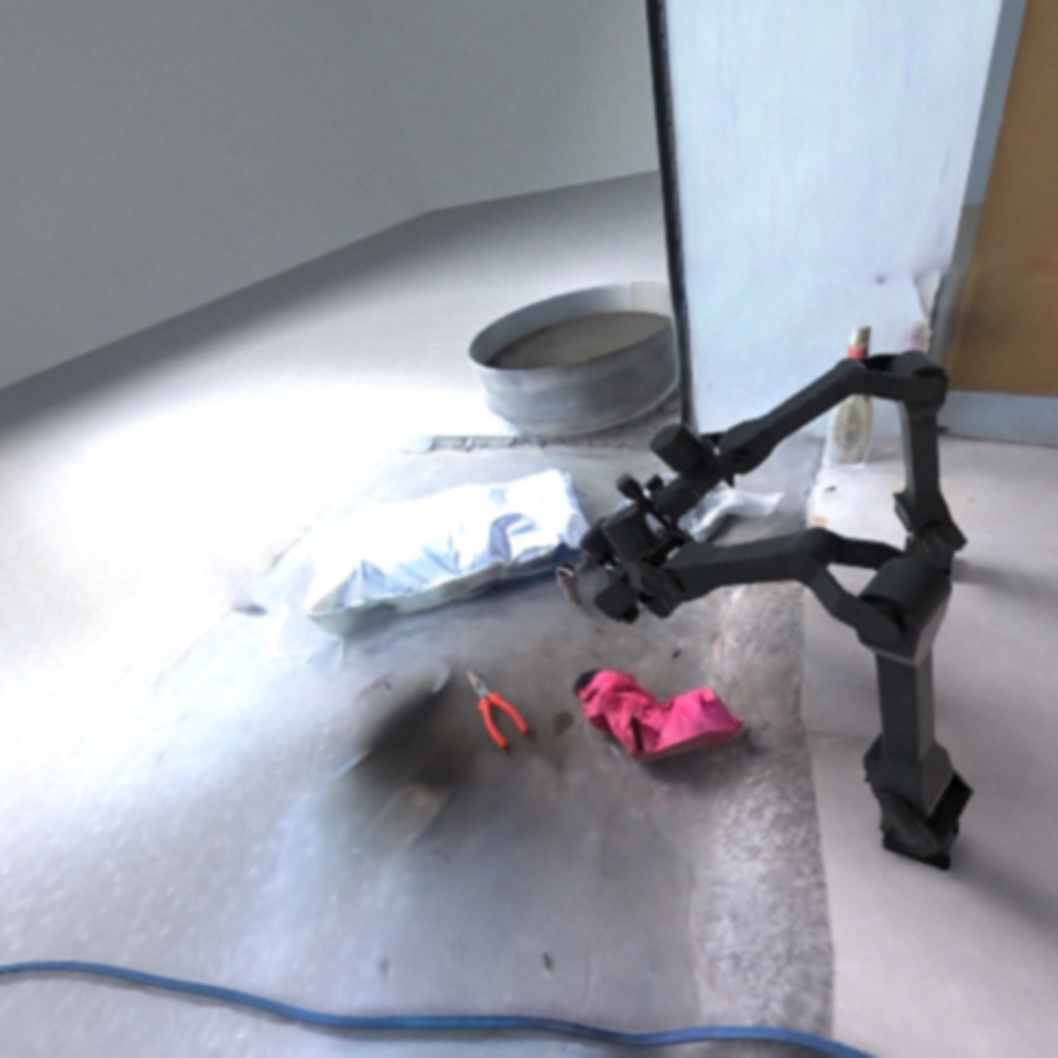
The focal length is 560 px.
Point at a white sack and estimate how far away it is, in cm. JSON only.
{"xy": [510, 527], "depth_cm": 128.3}
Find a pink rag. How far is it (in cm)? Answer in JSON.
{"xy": [622, 706], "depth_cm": 90.6}
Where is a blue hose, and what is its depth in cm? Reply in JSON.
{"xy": [693, 1037], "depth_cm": 60.3}
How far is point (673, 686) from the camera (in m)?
0.984
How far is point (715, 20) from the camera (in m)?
0.966
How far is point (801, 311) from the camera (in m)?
1.204
